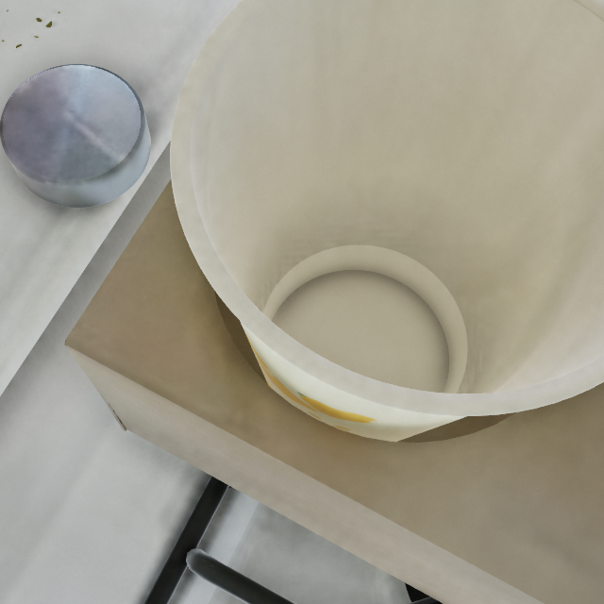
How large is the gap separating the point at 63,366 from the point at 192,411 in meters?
0.12

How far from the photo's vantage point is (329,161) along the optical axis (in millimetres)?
184

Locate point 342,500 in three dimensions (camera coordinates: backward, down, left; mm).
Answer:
(-148, 41, -8)

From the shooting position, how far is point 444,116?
0.17 meters

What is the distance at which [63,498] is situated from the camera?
238 mm

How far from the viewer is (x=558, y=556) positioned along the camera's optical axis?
14.0 cm

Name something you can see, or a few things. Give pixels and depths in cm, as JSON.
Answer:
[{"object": "stove grate", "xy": [202, 567], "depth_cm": 20.9}, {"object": "metal jar lid", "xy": [89, 133], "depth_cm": 22.5}, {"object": "patterned paper cup", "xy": [357, 149], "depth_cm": 18.3}]

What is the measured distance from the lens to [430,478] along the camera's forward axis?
0.473ft

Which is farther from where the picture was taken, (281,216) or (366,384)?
(281,216)

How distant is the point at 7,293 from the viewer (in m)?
0.22

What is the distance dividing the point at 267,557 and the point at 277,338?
0.18m

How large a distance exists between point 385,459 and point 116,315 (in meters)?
0.06

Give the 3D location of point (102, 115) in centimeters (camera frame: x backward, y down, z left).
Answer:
(-22.7, -5.8, 6.2)

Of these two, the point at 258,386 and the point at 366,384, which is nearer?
the point at 366,384

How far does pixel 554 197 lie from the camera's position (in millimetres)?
163

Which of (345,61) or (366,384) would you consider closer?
(366,384)

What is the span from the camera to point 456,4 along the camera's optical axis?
5.73 inches
